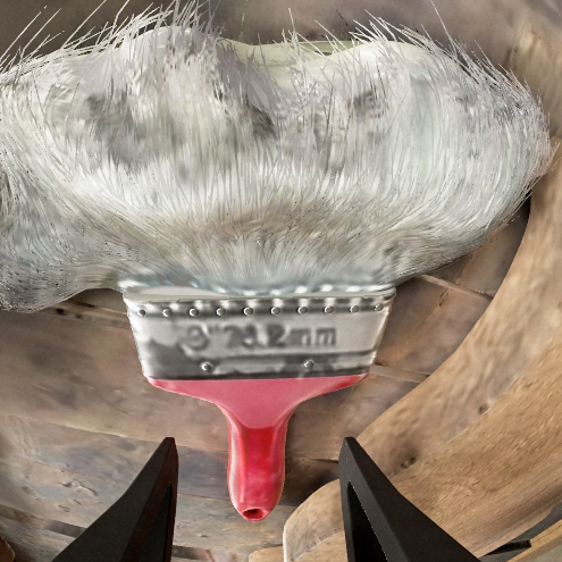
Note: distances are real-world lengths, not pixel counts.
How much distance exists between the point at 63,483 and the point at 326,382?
0.19 meters

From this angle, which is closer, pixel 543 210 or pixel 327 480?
pixel 543 210

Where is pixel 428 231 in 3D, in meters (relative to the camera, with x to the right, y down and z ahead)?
(0.032, -0.011, 0.082)

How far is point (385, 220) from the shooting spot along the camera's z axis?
0.264 feet

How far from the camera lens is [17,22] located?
0.226ft

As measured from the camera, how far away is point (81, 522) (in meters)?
0.23

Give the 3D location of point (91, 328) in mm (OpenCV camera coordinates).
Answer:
(-63, 15, 123)

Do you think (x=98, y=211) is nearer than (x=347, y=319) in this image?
Yes

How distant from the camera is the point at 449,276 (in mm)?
119

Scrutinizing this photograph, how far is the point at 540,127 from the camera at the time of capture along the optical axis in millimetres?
73

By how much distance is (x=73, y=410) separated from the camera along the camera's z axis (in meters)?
0.15

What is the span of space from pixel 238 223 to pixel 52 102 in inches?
1.61

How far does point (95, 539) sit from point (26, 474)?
182 mm

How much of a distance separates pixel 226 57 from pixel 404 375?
0.13m

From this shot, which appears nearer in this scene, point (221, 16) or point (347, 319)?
point (221, 16)

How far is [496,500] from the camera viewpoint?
164mm

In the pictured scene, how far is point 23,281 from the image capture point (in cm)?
8.6
